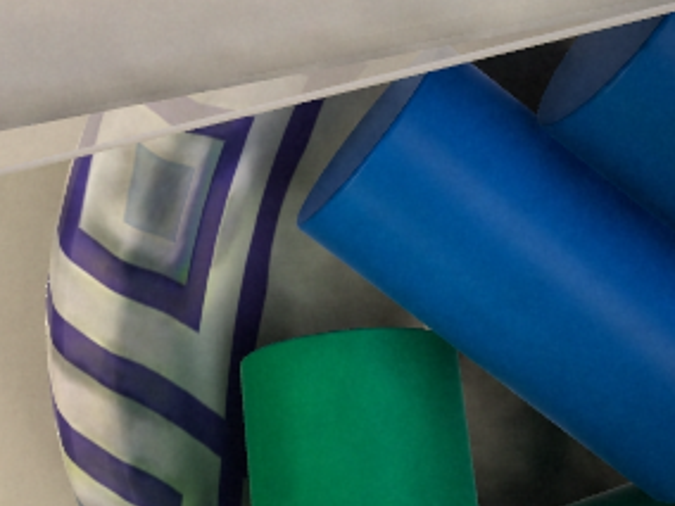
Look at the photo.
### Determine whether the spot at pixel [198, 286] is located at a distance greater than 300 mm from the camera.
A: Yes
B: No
B: No

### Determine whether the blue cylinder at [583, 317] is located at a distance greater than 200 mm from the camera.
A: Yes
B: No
B: No

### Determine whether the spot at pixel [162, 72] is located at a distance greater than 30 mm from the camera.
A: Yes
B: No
A: Yes

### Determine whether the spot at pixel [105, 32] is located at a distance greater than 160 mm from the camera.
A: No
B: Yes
A: No

